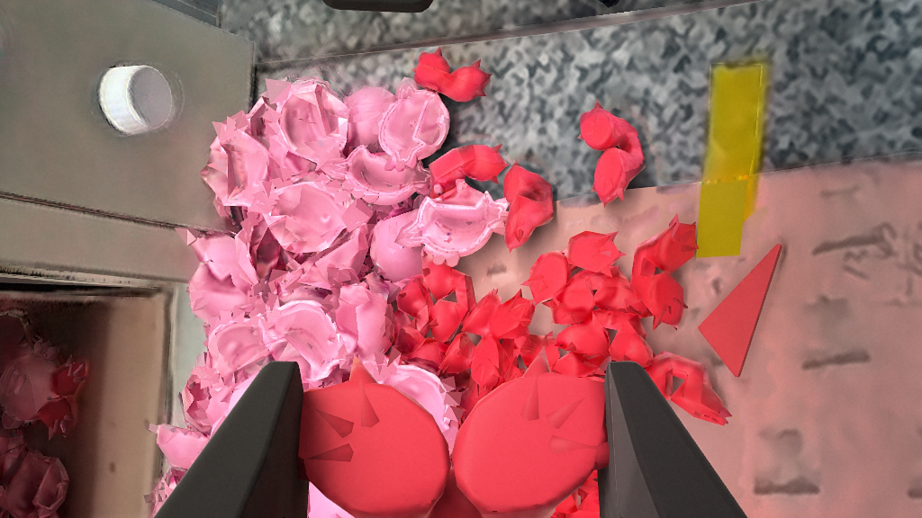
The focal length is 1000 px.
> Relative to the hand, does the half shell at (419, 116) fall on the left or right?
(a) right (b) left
(b)
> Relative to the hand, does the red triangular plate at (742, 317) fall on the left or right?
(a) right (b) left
(a)
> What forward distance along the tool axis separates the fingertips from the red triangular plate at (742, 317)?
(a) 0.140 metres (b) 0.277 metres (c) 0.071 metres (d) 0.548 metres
(a)
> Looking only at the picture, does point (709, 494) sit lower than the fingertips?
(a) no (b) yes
(b)
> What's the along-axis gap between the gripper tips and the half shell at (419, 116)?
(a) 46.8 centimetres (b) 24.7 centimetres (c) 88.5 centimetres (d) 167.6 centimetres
(b)
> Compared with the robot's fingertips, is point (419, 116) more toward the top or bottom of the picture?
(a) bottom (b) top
(b)
